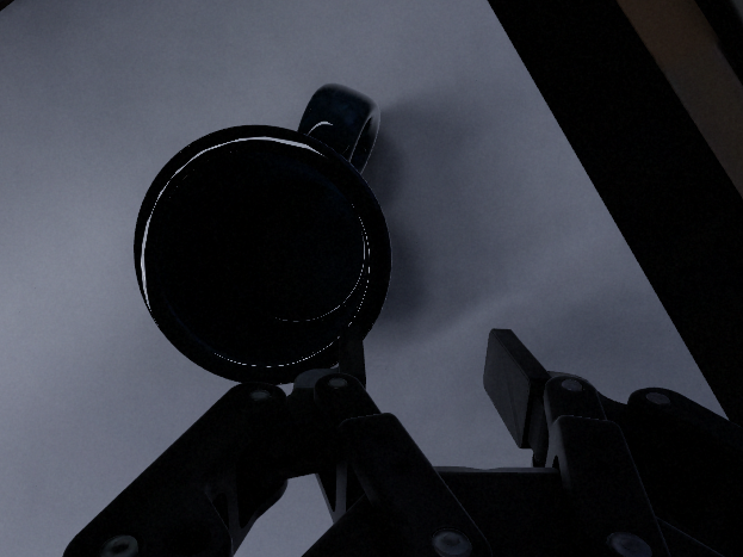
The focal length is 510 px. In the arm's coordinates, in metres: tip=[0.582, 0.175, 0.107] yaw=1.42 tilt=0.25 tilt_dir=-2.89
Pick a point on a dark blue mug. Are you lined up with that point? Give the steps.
Dark blue mug: at (249, 301)
Spot straight below the gripper: (407, 309)
Gap right in the image ≈ -0.089 m
Gap up in the image ≈ 0.004 m
Image right, in the arm's axes = (cos(yaw), sin(yaw)) = (cos(1.42), sin(1.42)) = (0.150, 0.989)
Image up, in the arm's axes = (-sin(yaw), cos(yaw)) = (-0.989, 0.150)
Move = gap right × image right + gap up × image up = -0.089 × (0.150, 0.989) + 0.004 × (-0.989, 0.150) = (-0.017, -0.087) m
Goal = tip + move = (0.582, 0.175) + (-0.017, -0.087) = (0.565, 0.088) m
Distance to move = √((-0.017)² + (-0.087)²) = 0.089 m
Lined up (within 0.02 m)? 0.089 ≥ 0.02, so no
